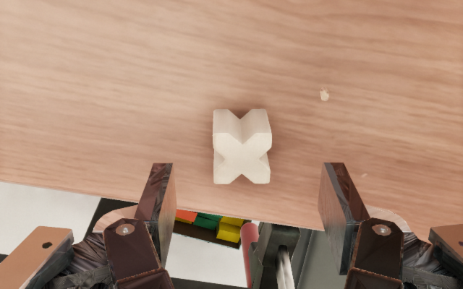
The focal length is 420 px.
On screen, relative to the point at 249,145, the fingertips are lower.
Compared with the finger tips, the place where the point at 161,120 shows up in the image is higher.
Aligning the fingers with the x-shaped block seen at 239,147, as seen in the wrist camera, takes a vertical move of 7 millimeters up.
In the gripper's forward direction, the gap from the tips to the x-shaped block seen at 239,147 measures 12 millimeters.
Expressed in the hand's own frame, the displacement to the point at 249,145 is 1 millimeter right, 8 millimeters up and 13 millimeters forward.
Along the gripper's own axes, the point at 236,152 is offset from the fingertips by 4 millimeters left, 5 millimeters up and 13 millimeters forward.
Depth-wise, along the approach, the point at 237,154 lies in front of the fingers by 13 millimeters.
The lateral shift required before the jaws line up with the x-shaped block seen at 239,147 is 3 millimeters left.
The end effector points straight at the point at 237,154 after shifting 4 millimeters left and 4 millimeters up.
